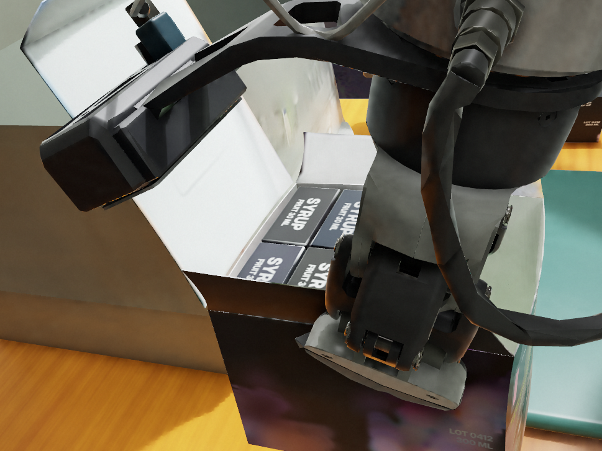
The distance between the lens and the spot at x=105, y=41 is 27 centimetres.
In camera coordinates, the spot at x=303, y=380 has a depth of 30 centimetres.
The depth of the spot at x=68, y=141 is 19 centimetres.
